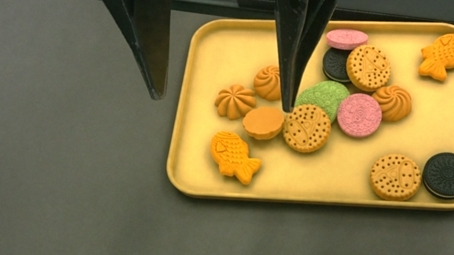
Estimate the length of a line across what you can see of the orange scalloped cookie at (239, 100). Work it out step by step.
Physical size ≈ 4.2 cm
Edges: (217, 108), (254, 95)
Apparent size = √((254 - 217)² + (108 - 95)²) = 39 px
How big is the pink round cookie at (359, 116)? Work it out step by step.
Physical size ≈ 4.6 cm
Edges: (359, 93), (359, 137)
Apparent size = 137 - 93 = 44 px
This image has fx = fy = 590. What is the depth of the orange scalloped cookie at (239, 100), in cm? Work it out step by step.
Depth = focal length · physical size / apparent size = 590 · 4.2 / 39 = 63.5 cm
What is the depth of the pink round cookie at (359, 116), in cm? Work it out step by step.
Depth = focal length · physical size / apparent size = 590 · 4.6 / 44 = 61.7 cm
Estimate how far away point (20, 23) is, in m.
0.714
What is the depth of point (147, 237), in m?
0.576
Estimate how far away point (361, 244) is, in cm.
55.8
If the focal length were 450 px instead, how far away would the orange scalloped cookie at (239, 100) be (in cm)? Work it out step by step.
Depth = focal length · physical size / apparent size = 450 · 4.2 / 39 = 48.5 cm
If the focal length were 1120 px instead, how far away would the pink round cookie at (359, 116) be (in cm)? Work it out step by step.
Depth = focal length · physical size / apparent size = 1120 · 4.6 / 44 = 117.1 cm
